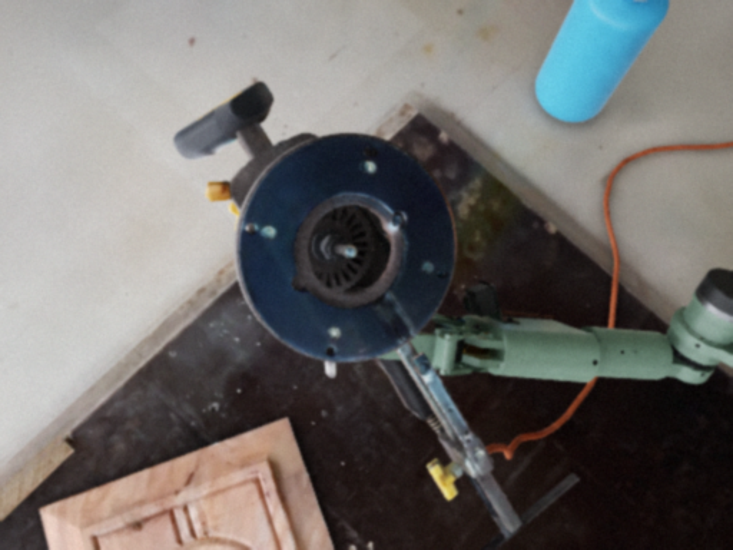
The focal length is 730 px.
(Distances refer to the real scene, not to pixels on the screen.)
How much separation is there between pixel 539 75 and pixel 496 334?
627mm

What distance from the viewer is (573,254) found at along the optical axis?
3.386 ft

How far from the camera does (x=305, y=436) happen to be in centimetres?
92.5

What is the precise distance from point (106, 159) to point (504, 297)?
0.60 meters

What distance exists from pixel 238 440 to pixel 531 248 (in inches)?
18.85

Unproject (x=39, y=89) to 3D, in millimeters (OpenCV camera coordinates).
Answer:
(-489, -277, 1090)

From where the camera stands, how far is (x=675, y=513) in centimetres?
92.6

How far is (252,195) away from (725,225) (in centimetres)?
86.8

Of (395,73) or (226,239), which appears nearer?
(226,239)

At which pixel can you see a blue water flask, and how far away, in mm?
(569,73), 1026 mm

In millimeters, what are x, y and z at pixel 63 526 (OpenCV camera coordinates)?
(-357, 296, 860)

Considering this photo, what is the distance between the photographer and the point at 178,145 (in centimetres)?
57.4

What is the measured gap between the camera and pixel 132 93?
1.10 m

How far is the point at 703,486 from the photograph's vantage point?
0.94 m

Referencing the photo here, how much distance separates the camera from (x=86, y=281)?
1.00 m

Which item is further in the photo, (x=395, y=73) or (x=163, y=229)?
(x=395, y=73)

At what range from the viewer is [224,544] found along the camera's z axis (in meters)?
0.86

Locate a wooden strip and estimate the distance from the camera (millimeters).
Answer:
(29, 481), 876 millimeters

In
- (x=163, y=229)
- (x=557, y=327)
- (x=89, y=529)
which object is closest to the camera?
(x=557, y=327)
